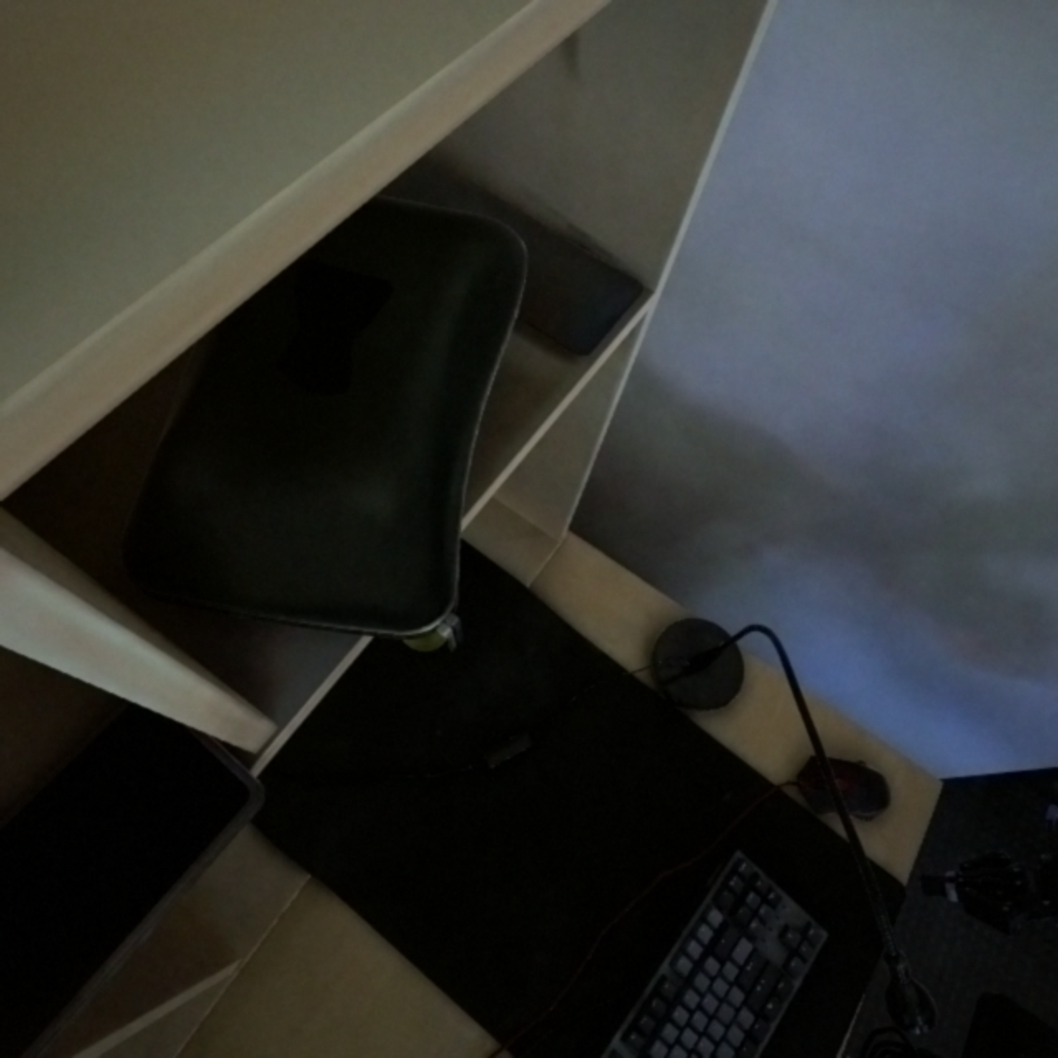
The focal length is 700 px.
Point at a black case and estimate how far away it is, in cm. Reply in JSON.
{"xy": [266, 445], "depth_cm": 28.1}
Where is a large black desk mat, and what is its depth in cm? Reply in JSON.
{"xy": [505, 915], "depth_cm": 76.3}
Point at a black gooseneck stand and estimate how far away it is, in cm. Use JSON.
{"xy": [723, 665], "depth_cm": 88.7}
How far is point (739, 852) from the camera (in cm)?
79.2
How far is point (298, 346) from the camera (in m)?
0.314
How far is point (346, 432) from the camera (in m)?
0.291
